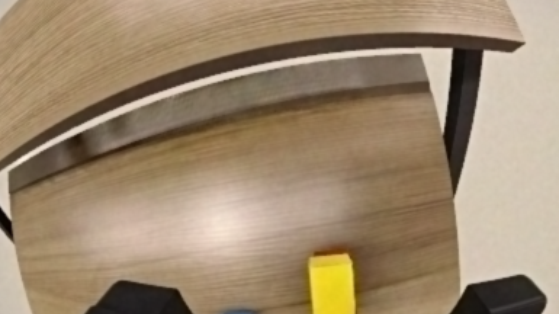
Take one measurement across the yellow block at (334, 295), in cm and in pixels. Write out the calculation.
Physical size ≈ 3.0 cm
Edges: (310, 297), (354, 295)
Size in the image = √((354 − 310)² + (297 − 295)²) = 44 px
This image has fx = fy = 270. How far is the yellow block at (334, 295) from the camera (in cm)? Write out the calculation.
Distance from the camera = focal length × physical size / size in the image = 270 × 3.0 / 44 = 18.4 cm
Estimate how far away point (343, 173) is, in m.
0.232
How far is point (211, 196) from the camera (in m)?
0.232
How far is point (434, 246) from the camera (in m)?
0.232
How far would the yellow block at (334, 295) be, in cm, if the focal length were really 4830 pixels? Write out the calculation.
Distance from the camera = focal length × physical size / size in the image = 4830 × 3.0 / 44 = 329.3 cm
